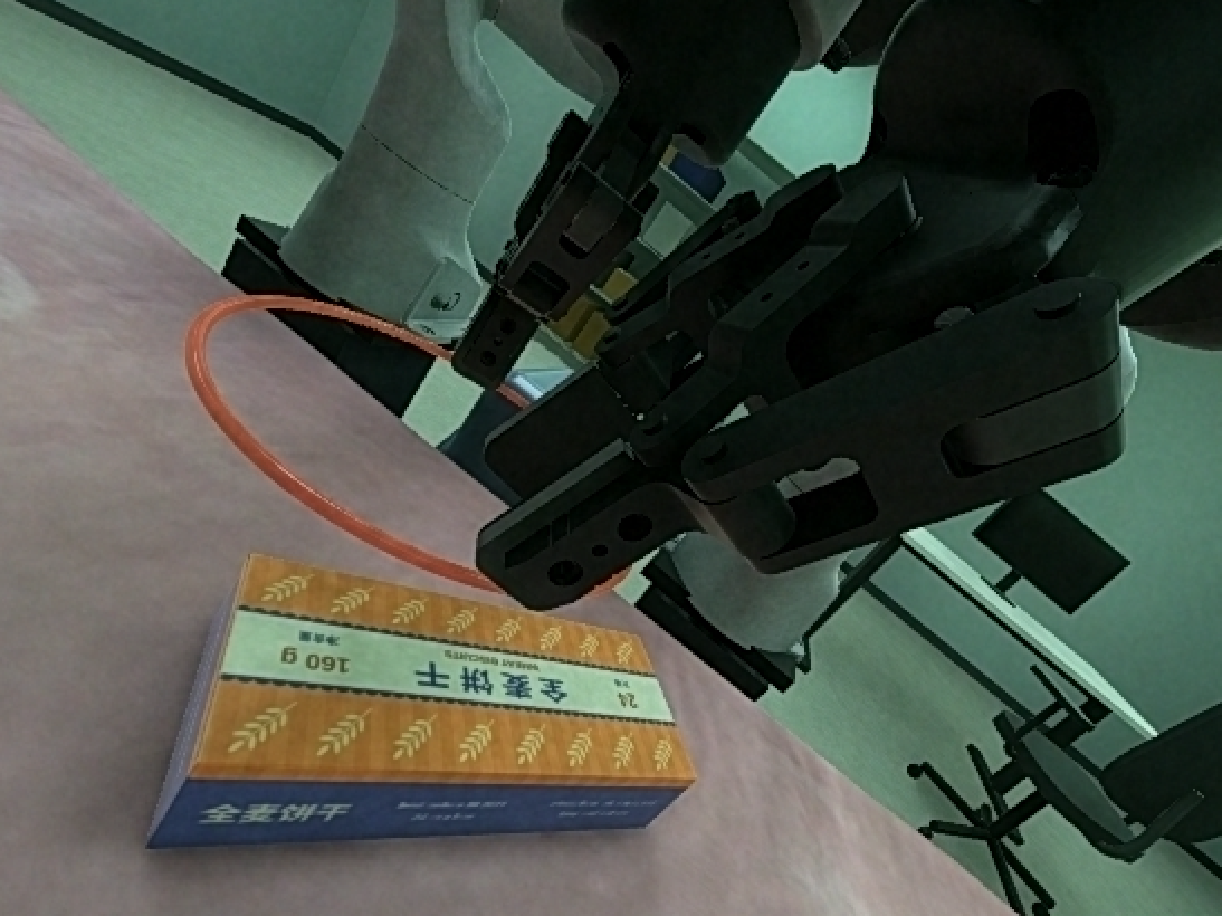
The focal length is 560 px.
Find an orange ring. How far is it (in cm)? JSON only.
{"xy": [291, 485], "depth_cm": 12.1}
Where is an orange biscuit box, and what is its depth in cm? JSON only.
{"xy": [412, 751], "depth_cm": 19.7}
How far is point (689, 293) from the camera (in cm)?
13.2
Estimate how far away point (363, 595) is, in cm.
23.5
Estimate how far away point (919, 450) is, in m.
0.077
